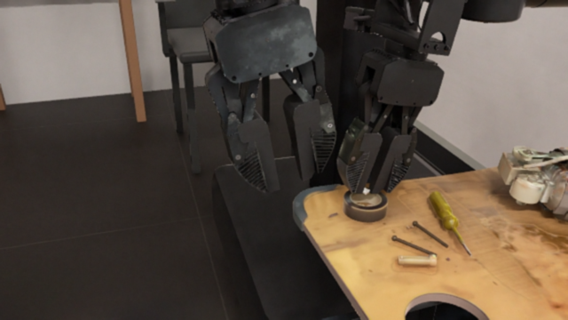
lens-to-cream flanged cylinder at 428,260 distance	51.5 cm
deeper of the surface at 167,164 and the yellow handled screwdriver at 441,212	the surface at 167,164
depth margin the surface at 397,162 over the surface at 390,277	8.2 cm
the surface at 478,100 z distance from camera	159.0 cm
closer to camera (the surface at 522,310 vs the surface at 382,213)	the surface at 522,310
